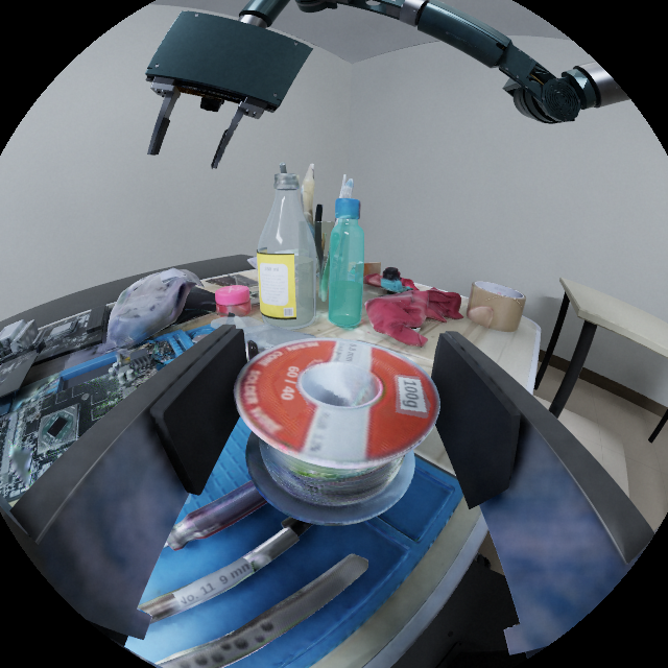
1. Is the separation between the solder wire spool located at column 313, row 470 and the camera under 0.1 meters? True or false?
true
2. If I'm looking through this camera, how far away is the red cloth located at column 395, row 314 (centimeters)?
About 28 centimeters.
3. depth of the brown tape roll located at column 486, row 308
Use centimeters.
Estimated at 32 centimeters.
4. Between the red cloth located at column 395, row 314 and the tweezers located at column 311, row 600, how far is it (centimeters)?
About 27 centimeters apart.
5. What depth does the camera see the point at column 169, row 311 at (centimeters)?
Approximately 27 centimeters.
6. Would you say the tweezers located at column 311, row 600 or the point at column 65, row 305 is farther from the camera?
The point at column 65, row 305.
